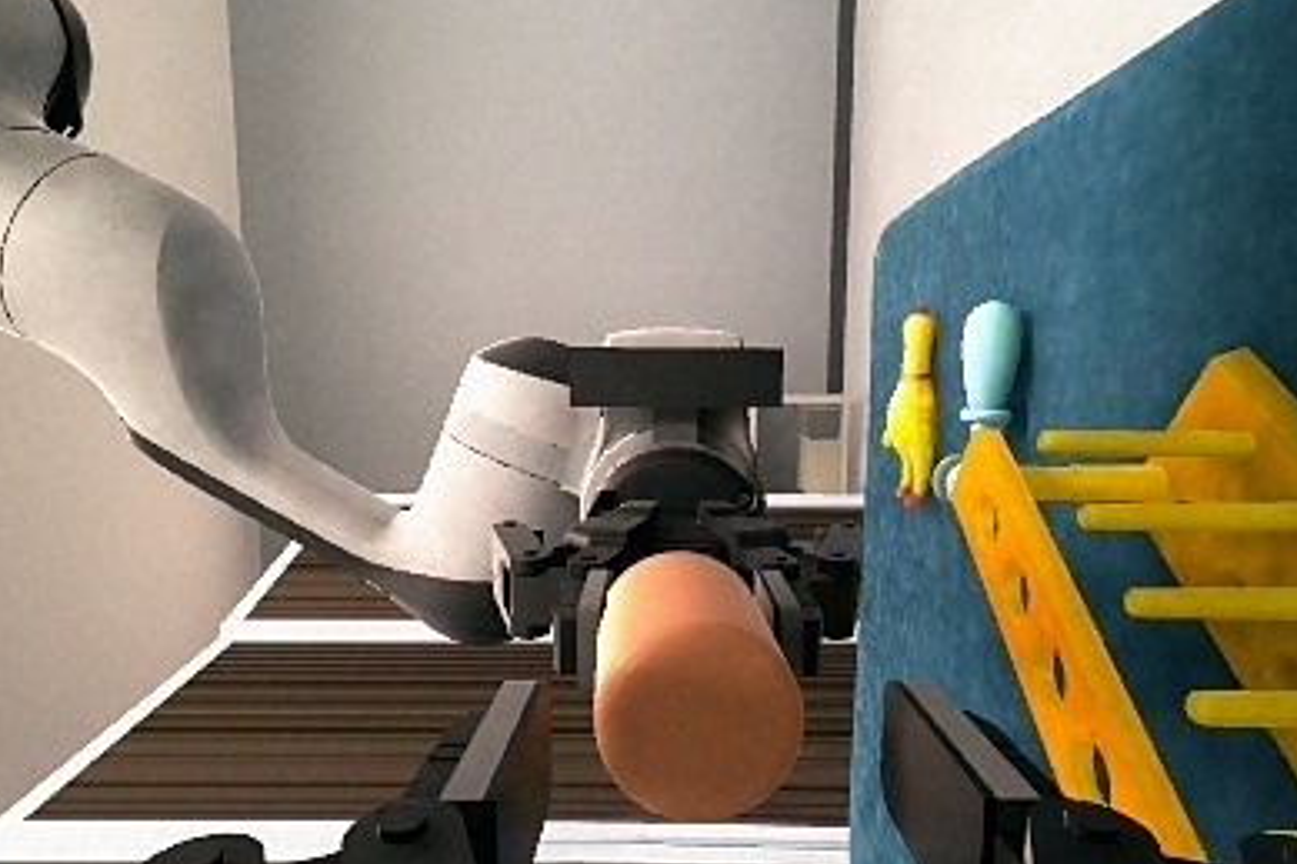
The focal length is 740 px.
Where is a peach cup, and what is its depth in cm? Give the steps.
Location: (718, 708)
Endpoints: (596, 685), (796, 685)
Size in the image = 796 - 596 = 200 px
True size ≈ 3.5 cm
Distance = focal length × true size / size in the image = 740 × 3.5 / 200 = 12.9 cm
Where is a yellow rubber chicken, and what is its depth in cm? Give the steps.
Location: (918, 445)
Endpoints: (910, 314), (910, 507)
Size in the image = 507 - 314 = 193 px
True size ≈ 14.8 cm
Distance = focal length × true size / size in the image = 740 × 14.8 / 193 = 56.7 cm
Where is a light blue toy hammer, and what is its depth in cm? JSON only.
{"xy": [1001, 338], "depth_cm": 41.9}
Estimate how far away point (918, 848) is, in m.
0.106
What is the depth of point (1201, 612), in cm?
19.8
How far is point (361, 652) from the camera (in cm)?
131.6
